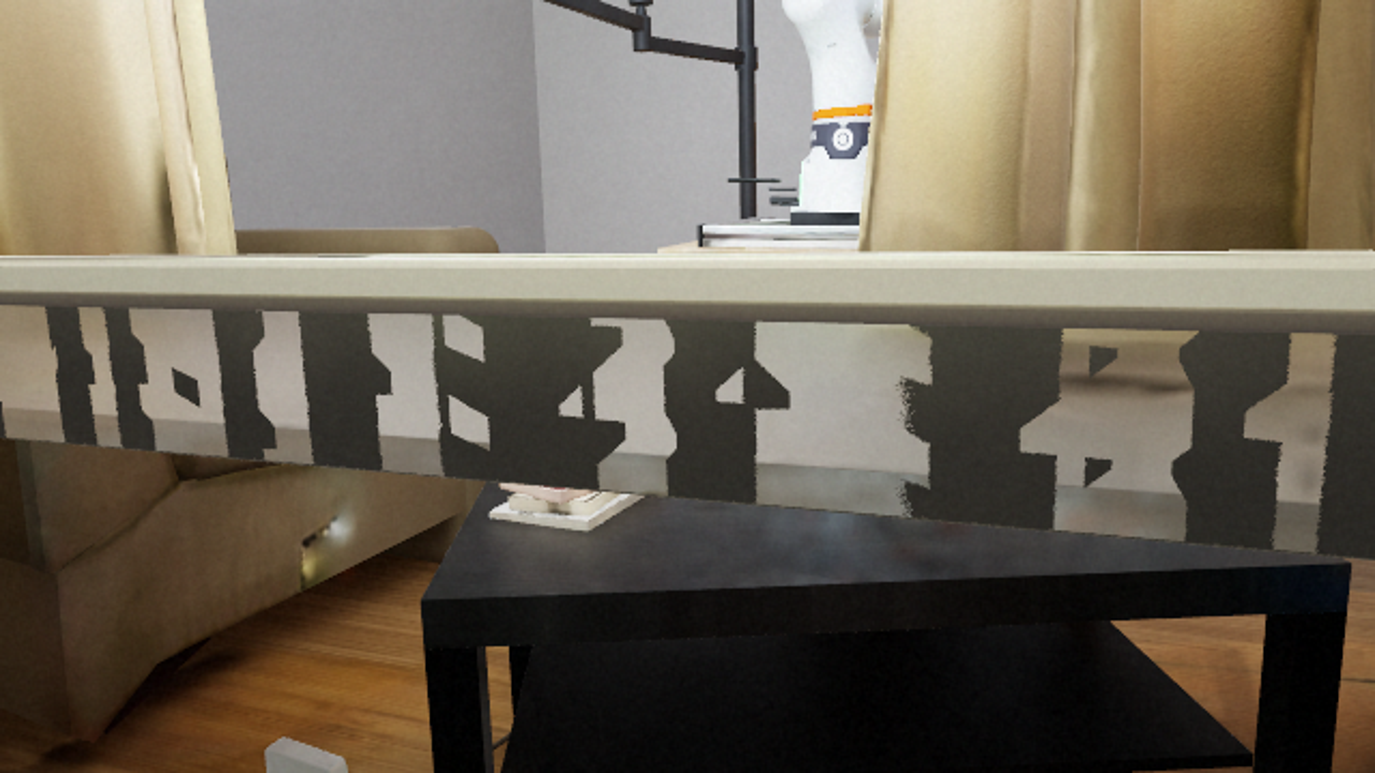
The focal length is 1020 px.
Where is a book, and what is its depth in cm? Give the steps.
Location: (579, 507)
Opposite edges: (509, 503), (608, 503)
Size in pixels = 608 - 509 = 99 px
Real size ≈ 11.4 cm
Depth = focal length * real size / size in pixels = 1020 * 11.4 / 99 = 117.5 cm
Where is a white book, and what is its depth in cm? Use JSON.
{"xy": [503, 512], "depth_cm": 119.3}
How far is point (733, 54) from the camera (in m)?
2.027
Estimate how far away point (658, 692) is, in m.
1.252
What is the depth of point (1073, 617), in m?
0.992
